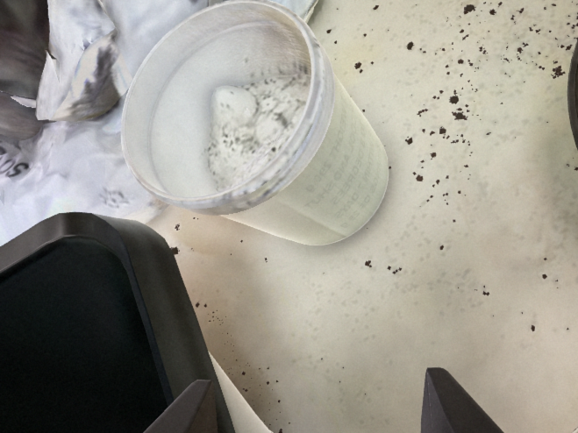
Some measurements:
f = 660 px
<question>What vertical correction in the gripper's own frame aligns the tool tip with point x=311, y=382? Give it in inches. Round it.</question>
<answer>down: 6</answer>
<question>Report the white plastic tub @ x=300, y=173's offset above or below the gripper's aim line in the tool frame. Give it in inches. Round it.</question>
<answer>down: 1</answer>
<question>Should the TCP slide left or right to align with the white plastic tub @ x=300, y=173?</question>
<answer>left</answer>
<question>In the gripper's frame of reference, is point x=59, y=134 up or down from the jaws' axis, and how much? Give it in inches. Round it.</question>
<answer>down: 2</answer>
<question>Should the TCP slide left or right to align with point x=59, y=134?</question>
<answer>left</answer>
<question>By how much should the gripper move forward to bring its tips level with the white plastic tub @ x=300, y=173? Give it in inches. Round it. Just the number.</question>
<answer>6</answer>
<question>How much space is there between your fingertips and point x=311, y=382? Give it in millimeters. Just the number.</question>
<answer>218</answer>
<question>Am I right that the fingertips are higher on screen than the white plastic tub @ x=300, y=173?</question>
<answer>no</answer>
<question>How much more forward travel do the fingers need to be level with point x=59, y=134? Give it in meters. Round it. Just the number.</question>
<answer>0.25</answer>
